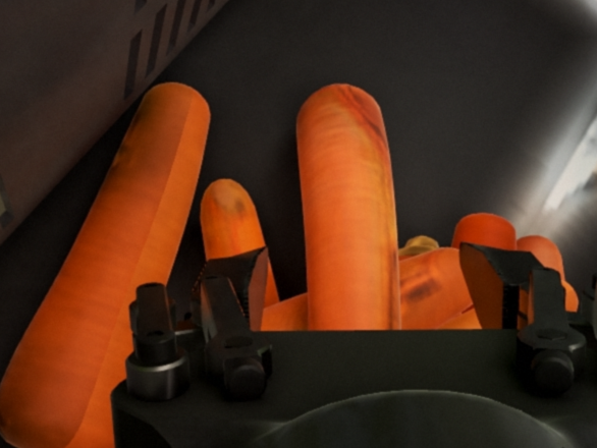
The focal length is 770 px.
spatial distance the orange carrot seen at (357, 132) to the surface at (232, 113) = 0.07 m
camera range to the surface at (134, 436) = 0.12 m
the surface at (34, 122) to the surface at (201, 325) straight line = 0.10 m
